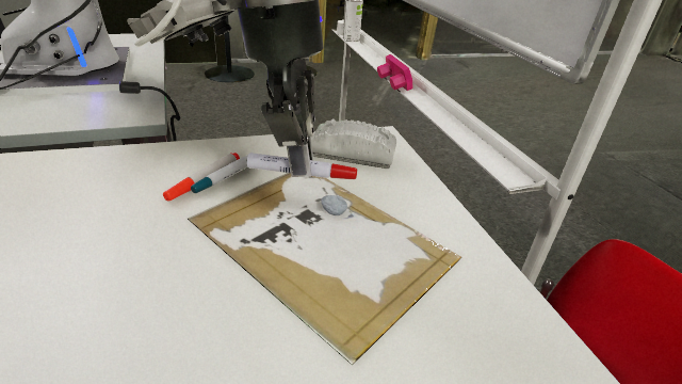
Prompt: Tell me how far it is between the board at (303, 255) and the whiteboard stand at (531, 178). Measure in cm.
Response: 54.1cm

Prompt: Does the board at (303, 255) lie farther from the camera than the whiteboard stand at (531, 178)? True or false?
Response: false

Prompt: Is the grey whiteboard eraser at (347, 136) in front of the marker at (270, 163), as seen from the camera? True or false?
Response: false

Prompt: Report the depth value at point (463, 26). Measure in cm.
Response: 97.6cm

Prompt: i need the depth for point (554, 293)
Measure in cm.
Response: 60.2cm

